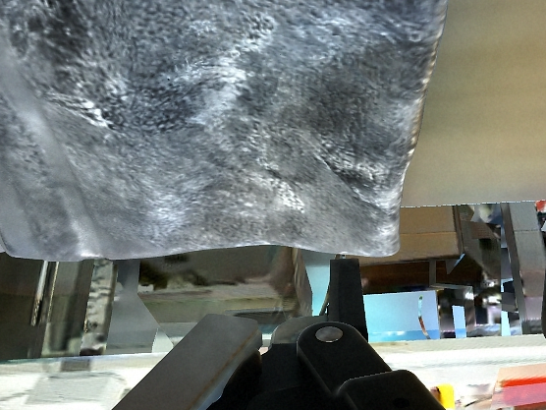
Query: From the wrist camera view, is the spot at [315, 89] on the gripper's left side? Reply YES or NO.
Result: YES
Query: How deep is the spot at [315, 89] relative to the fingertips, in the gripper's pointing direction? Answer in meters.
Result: about 0.061 m
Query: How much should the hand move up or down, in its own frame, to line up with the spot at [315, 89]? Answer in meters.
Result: 0.043 m up
